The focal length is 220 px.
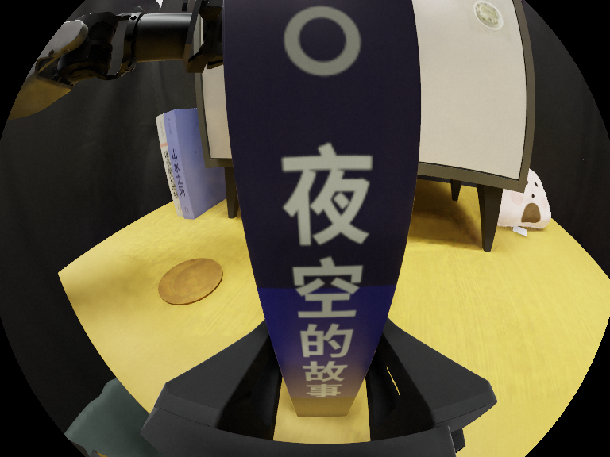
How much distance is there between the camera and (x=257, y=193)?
0.04 metres

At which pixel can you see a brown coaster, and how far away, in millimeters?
(184,280), 267 millimeters

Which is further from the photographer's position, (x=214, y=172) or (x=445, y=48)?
(x=214, y=172)

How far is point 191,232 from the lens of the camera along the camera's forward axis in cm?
40.3

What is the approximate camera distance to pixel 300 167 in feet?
0.13

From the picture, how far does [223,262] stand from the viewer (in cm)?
31.0

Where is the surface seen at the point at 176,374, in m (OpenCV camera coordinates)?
(-0.119, 0.136, 0.147)

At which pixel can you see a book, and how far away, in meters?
(306, 69), 0.032 meters

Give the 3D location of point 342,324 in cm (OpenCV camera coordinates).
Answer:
(1.2, 2.9, 6.2)

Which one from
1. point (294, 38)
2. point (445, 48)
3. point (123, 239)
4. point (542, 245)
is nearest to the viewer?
point (294, 38)

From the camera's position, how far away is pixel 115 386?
1.948ft

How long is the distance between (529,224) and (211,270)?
65.0 centimetres

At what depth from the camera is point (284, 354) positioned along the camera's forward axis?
0.07m

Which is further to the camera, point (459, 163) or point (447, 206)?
point (447, 206)

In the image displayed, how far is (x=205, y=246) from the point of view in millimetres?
353

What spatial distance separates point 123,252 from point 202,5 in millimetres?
445

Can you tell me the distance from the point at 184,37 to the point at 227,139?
196mm

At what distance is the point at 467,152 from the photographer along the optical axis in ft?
0.72

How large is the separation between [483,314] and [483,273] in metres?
0.09
